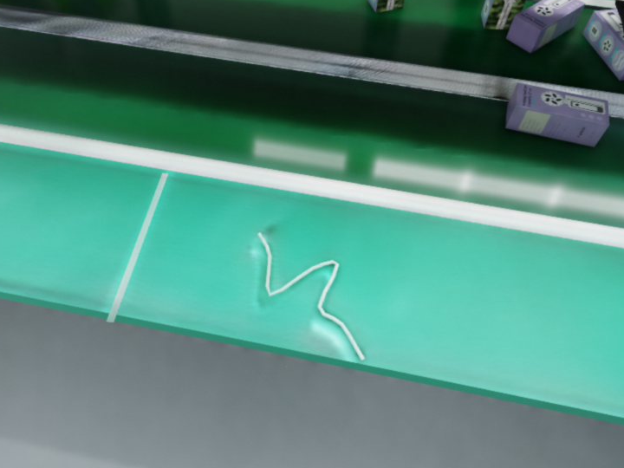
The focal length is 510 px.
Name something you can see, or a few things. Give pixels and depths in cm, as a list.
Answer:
- white string [321,299]: 87.2 cm
- lilac box [584,117]: 108.1 cm

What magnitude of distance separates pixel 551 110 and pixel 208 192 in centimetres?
73.7

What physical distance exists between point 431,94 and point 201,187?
0.583 metres

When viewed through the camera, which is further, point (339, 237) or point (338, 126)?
point (338, 126)

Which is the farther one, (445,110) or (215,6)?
(215,6)

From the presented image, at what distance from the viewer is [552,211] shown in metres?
1.020

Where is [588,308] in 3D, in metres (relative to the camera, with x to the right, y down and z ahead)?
(0.478, 0.128, 0.888)

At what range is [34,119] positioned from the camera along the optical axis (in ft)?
3.662

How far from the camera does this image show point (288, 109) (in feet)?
3.808

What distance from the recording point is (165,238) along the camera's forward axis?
36.99 inches

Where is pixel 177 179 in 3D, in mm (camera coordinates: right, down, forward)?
(-269, -108, 1021)

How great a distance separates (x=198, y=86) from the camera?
1.196 meters

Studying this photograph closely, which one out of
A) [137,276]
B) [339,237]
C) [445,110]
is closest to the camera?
[137,276]

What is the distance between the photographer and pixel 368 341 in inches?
33.04

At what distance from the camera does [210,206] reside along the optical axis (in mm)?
985

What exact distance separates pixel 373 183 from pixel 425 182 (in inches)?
4.29

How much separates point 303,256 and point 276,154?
0.865 ft

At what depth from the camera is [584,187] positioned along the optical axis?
105.8 centimetres
